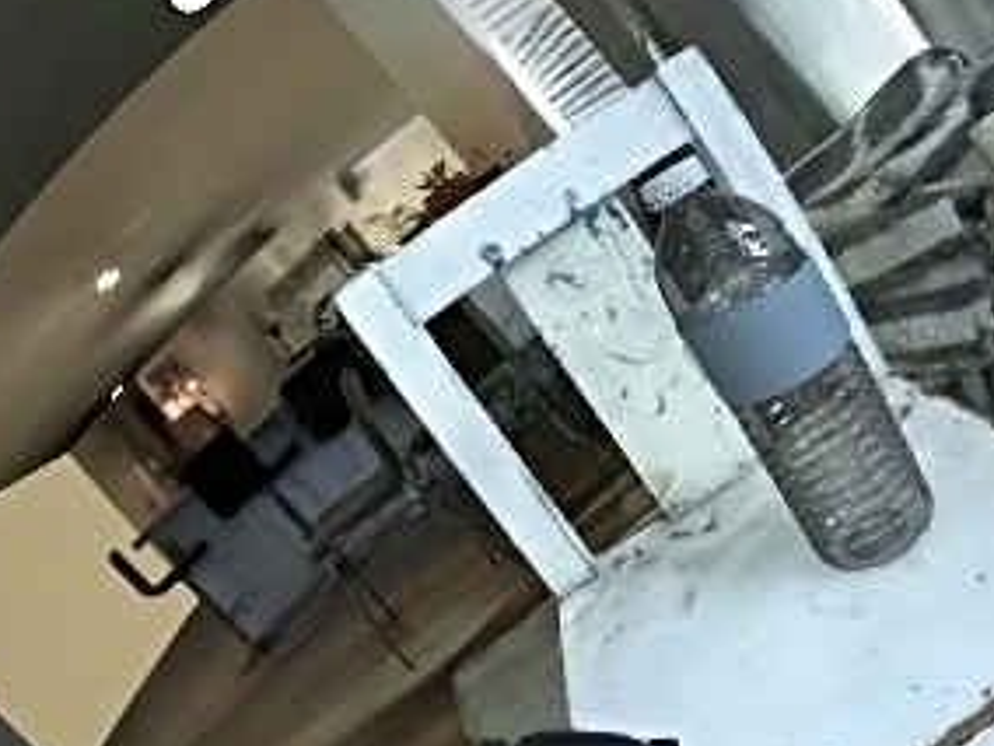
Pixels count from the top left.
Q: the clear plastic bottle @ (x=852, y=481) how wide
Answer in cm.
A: approximately 6.0 centimeters
